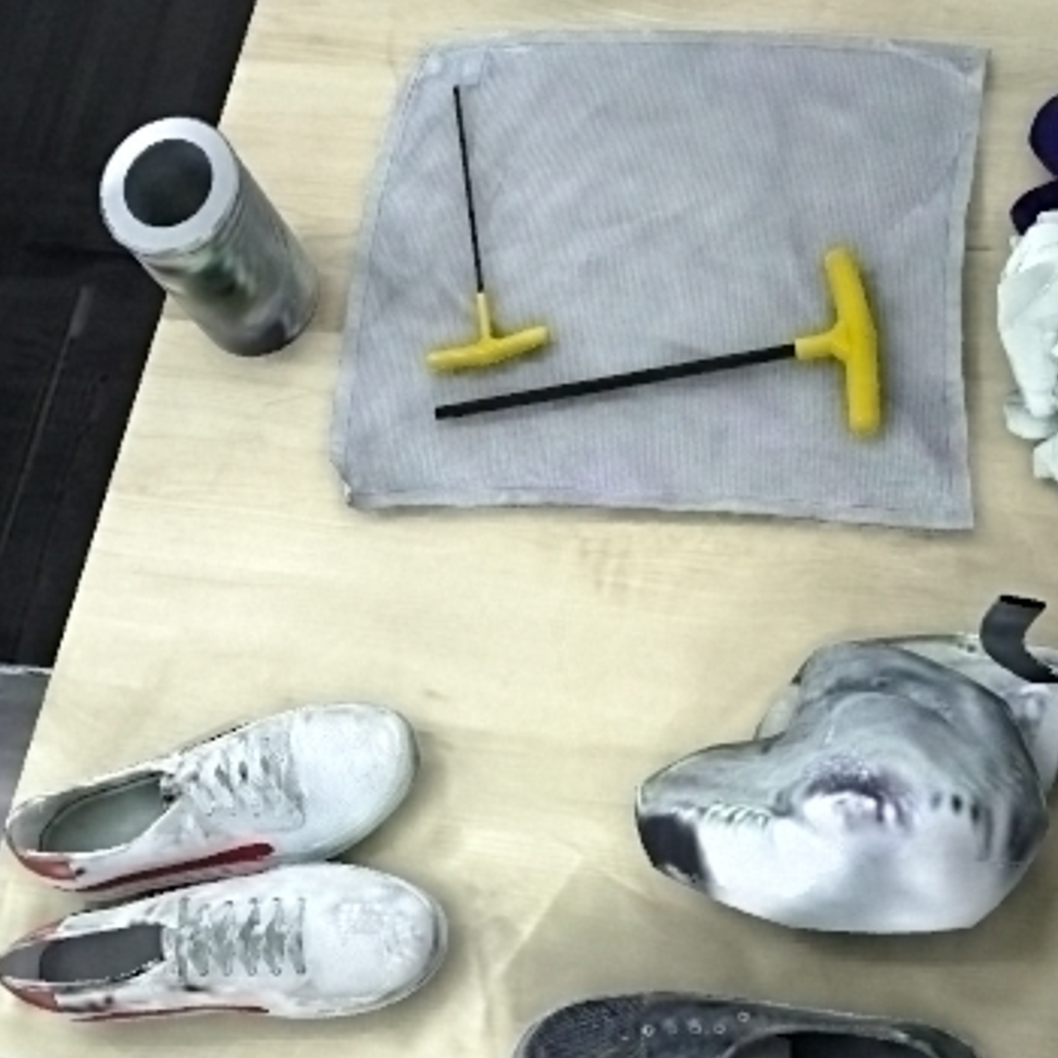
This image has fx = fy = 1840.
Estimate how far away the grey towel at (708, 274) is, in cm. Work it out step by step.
Real size ≈ 40.8 cm
Edges: (353, 263), (961, 283)
Size in pixels = √((961 - 353)² + (283 - 263)²) = 608 px
Depth = focal length × real size / size in pixels = 1840 × 40.8 / 608 = 123.5 cm
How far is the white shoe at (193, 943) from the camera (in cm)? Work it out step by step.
Real size ≈ 24.6 cm
Edges: (6, 946), (446, 939)
Size in pixels = √((446 - 6)² + (946 - 939)²) = 440 px
Depth = focal length × real size / size in pixels = 1840 × 24.6 / 440 = 102.9 cm
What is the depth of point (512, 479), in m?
1.165
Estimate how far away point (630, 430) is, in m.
1.165
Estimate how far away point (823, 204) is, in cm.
120.1
